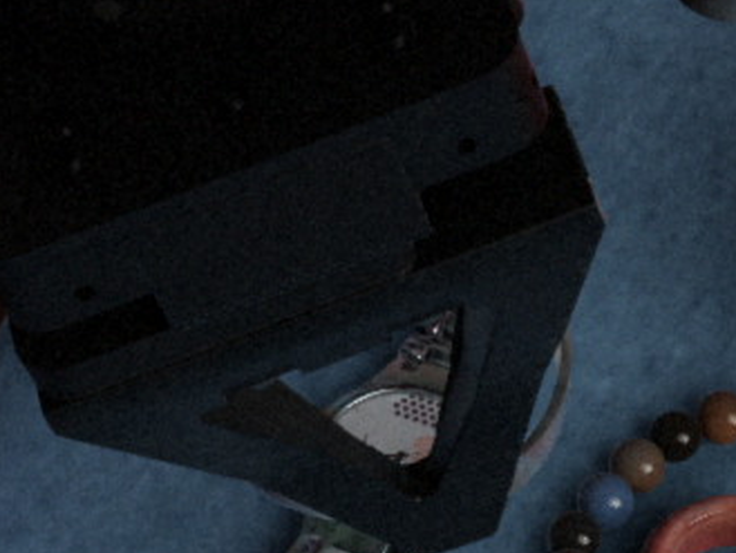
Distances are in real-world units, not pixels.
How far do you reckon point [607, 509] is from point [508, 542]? Roughly 0.016m.
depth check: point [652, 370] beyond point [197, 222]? Yes.
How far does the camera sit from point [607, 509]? Roughly 0.535m.
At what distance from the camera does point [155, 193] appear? Roughly 0.398m.
